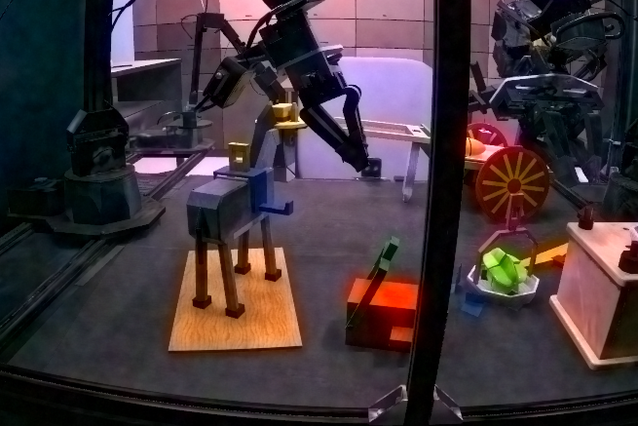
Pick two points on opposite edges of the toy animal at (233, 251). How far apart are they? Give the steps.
True size ~ 16.1 cm
Opposite edges: (229, 176), (238, 317)
Size in the image = sqrt((238 - 229)**2 + (317 - 176)**2) = 141 px
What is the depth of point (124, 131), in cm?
80.1
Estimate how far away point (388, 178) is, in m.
1.080
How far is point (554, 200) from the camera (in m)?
0.918
